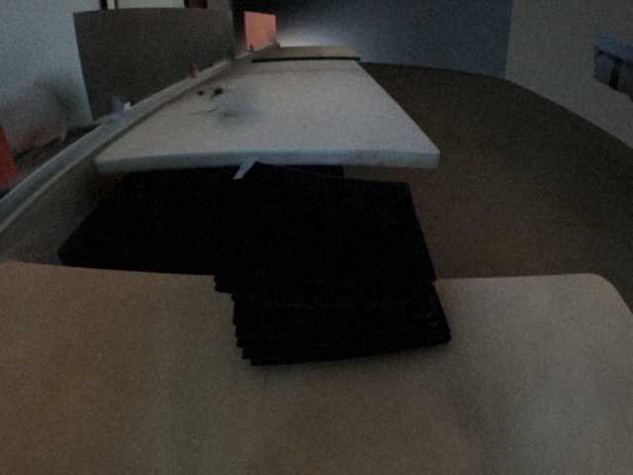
Query: Estimate how far from the lens the folded black towel located at [315, 211] is.
Result: About 0.247m
Query: How far away from the viewer does the spot at [108, 355] sit?
Result: About 0.252m
Query: checking depth order, the spot at [111, 184] or the spot at [541, 292] nearer the camera?
Result: The spot at [541, 292]
